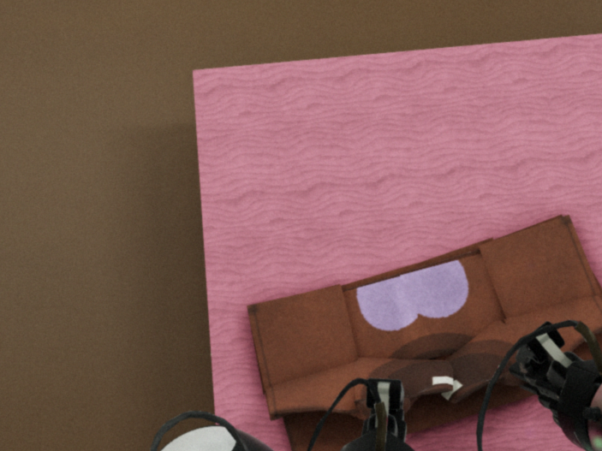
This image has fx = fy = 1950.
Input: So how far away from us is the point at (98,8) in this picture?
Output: 1.95 m
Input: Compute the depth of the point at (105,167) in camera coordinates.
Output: 1.90 m
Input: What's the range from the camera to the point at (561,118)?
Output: 1.79 m
